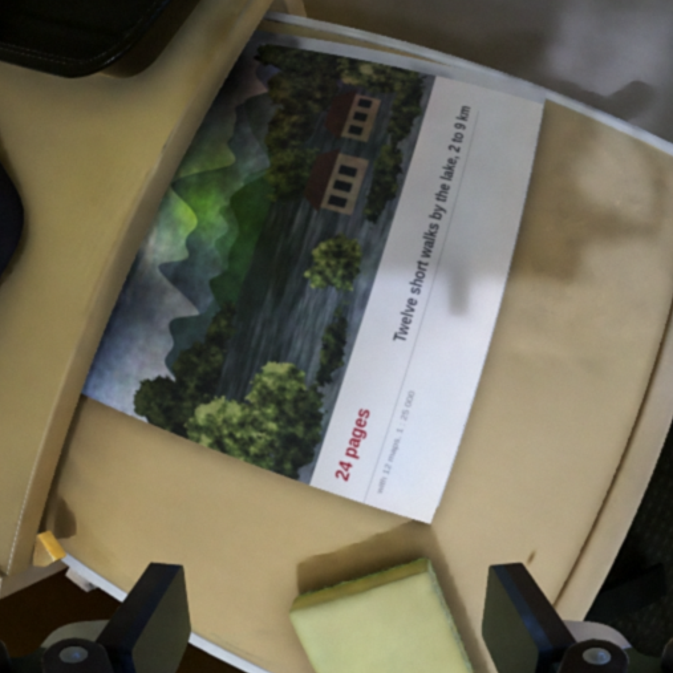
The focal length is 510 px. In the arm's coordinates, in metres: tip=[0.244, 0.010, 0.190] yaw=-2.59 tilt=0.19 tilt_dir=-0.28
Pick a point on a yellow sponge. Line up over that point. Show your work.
Yellow sponge: pixel (388, 623)
Going straight down, the gripper lands at: (366, 501)
Error right in the picture ≈ 0.012 m
Error up in the picture ≈ -0.052 m
Picture right, in the arm's axes = (cos(yaw), sin(yaw)) = (cos(-2.59), sin(-2.59)) = (-0.852, -0.524)
Picture up, in the arm's axes = (-sin(yaw), cos(yaw)) = (0.524, -0.852)
Move = error right × picture right + error up × picture up = 0.012 × (-0.852, -0.524) + (-0.052) × (0.524, -0.852) = (-0.037, 0.038) m
Target = tip + move = (0.244, 0.010) + (-0.037, 0.038) = (0.207, 0.048) m
Distance to move = √((-0.037)² + 0.038²) = 0.053 m
Lined up already (within 0.02 m)? 0.053 ≥ 0.02, so no
